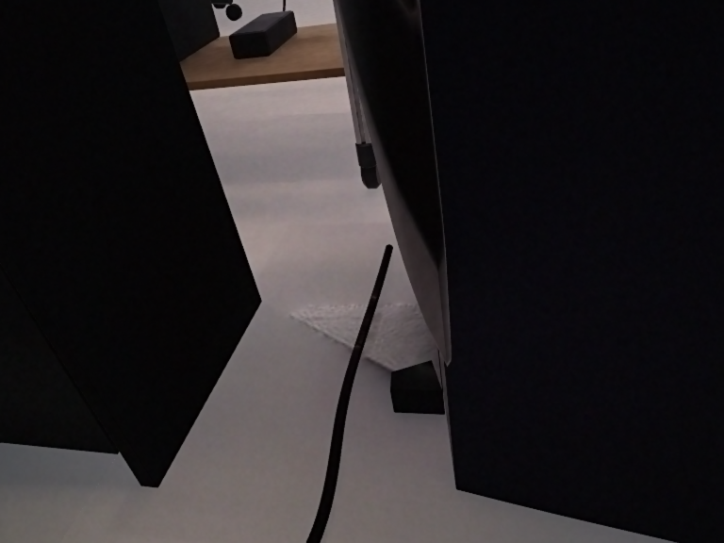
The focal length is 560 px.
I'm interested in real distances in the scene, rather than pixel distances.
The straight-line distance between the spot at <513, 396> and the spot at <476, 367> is 2.8 cm.
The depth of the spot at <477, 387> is 33.9 cm.
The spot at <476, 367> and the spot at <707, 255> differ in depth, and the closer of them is the spot at <707, 255>.
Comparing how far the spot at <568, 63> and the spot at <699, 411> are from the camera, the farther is the spot at <699, 411>.
